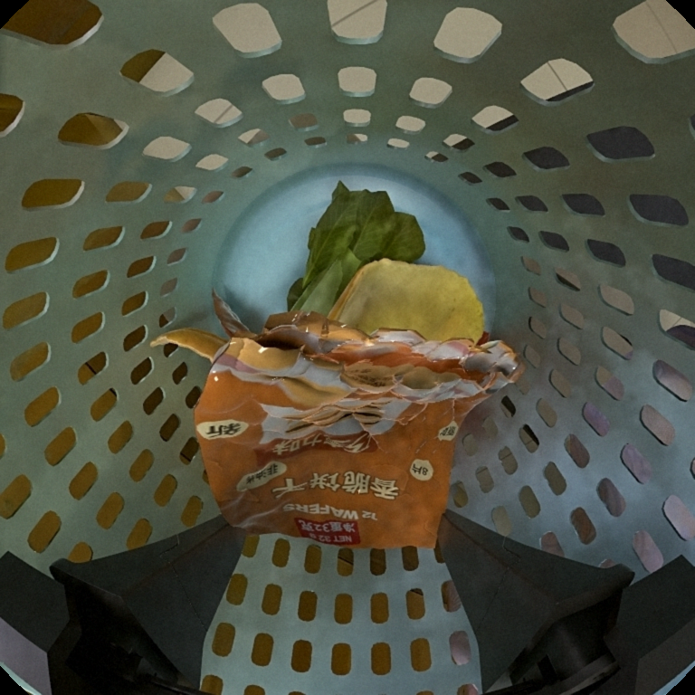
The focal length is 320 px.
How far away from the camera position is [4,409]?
6.2 centimetres

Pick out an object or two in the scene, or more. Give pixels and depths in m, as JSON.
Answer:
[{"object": "fruit peel", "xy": [182, 337], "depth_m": 0.132}, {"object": "light blue basket", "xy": [287, 191], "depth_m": 0.190}, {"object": "orange snack bag", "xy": [271, 438], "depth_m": 0.087}]

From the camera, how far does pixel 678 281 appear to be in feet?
0.33

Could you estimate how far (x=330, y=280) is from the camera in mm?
171

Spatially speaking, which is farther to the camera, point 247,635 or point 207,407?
point 247,635

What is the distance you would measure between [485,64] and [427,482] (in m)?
0.12

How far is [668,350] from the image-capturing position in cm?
6.9

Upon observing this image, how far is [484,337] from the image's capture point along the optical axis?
208 mm

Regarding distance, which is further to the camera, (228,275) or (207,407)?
(228,275)

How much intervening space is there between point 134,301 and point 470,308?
321mm

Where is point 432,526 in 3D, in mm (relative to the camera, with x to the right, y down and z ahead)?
(33, 71, 112)

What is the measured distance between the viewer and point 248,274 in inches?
8.49

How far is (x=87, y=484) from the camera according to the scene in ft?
0.52

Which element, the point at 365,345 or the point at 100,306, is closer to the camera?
the point at 365,345

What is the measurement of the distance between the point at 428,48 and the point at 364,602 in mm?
227

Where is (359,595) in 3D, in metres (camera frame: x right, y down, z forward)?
(0.007, 0.141, 0.147)

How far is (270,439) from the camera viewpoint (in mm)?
87
